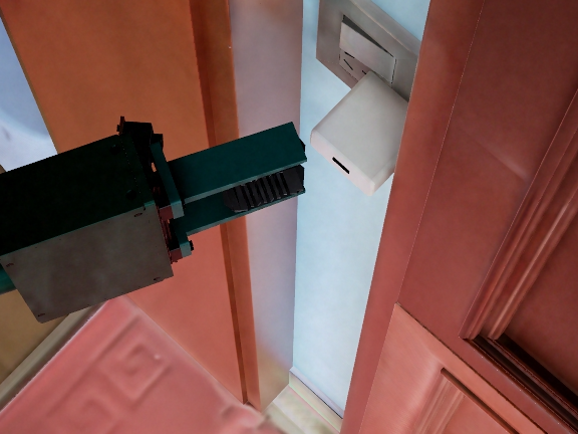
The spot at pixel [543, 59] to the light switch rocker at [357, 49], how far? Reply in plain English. It's about 34.2 centimeters.
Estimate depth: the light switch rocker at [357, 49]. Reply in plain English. Roughly 89.0 centimeters.
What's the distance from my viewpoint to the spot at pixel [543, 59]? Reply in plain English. I'd estimate 55.4 centimeters.
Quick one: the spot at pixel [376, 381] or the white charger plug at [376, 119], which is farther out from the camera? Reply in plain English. The spot at pixel [376, 381].
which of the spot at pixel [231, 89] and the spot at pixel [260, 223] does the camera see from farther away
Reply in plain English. It would be the spot at pixel [260, 223].
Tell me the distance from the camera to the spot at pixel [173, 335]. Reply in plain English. That's 205.5 centimeters.
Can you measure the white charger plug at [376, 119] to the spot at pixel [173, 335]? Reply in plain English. Best guess: 119.5 centimeters.
